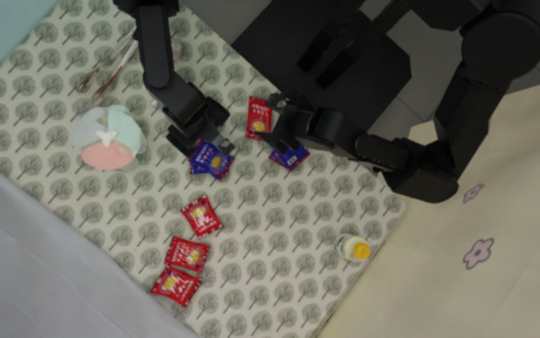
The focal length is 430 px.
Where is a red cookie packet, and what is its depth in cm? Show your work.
Location: (179, 253)
Edges: (168, 249), (206, 260)
Size in pixels = √((206 - 168)² + (260 - 249)²) = 40 px
True size ≈ 9.5 cm
Distance from the camera = focal length × true size / size in pixels = 430 × 9.5 / 40 = 102.1 cm
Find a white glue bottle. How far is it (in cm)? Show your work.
Location: (346, 250)
Edges: (346, 258), (353, 235)
Size in pixels = √((353 - 346)² + (258 - 235)²) = 24 px
True size ≈ 5.7 cm
Distance from the camera = focal length × true size / size in pixels = 430 × 5.7 / 24 = 102.1 cm
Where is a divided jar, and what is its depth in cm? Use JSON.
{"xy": [93, 143], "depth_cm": 89.5}
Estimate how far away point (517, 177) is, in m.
0.776
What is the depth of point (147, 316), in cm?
95.3
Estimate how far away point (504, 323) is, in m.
0.572
